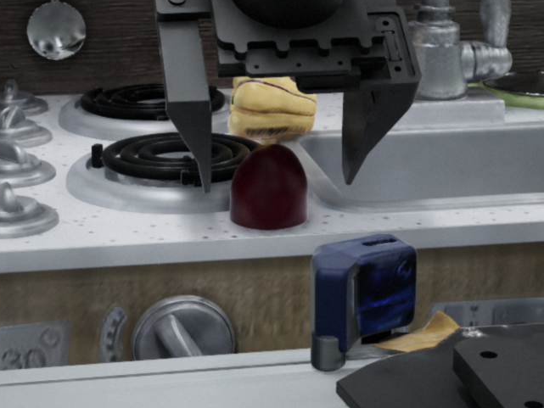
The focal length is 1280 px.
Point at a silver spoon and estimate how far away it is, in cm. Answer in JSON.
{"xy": [60, 25], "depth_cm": 97.9}
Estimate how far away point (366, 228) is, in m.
0.666
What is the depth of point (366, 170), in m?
0.862
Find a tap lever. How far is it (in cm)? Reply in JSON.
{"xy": [494, 2], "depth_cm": 89.8}
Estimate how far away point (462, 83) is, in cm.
89.8
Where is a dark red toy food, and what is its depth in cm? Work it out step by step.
Location: (261, 205)
Endpoints: (268, 144), (268, 230)
Apparent span = 230 − 144 = 86 px
Physical span ≈ 4.5 cm
Depth = focal length × physical span ÷ apparent span = 1280 × 4.5 ÷ 86 = 67.0 cm
